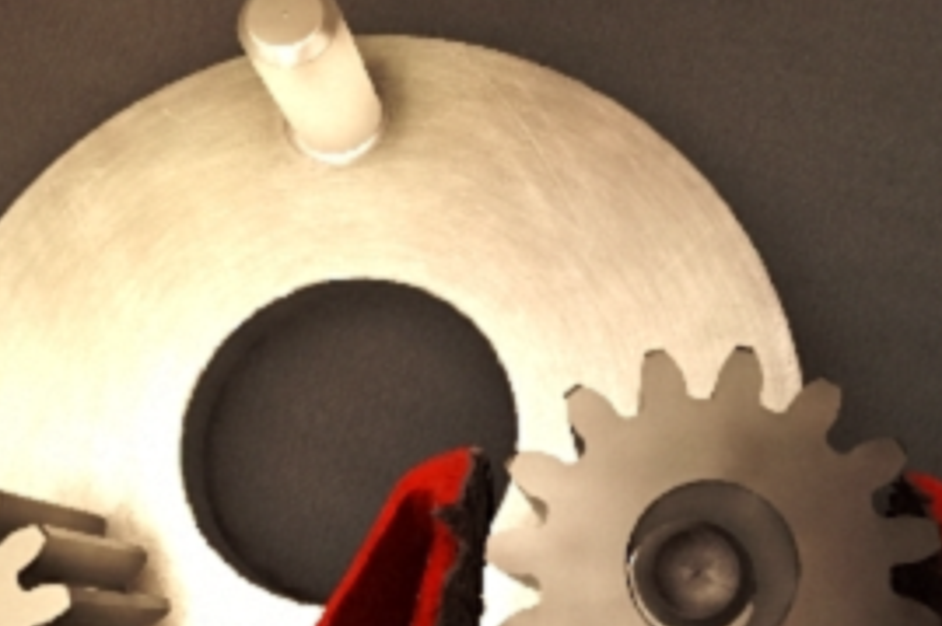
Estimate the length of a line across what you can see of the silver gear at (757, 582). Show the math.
Real size ≈ 3.6 cm
Opposite edges: (518, 582), (888, 582)
Apparent size = 888 - 518 = 370 px
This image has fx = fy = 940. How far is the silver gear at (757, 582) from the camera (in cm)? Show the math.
Distance from the camera = focal length · real size / apparent size = 940 · 3.6 / 370 = 9.1 cm
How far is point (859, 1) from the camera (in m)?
0.166
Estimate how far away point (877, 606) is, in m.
0.083
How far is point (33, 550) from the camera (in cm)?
11.1
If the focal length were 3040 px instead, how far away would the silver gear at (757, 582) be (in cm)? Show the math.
Distance from the camera = focal length · real size / apparent size = 3040 · 3.6 / 370 = 29.6 cm
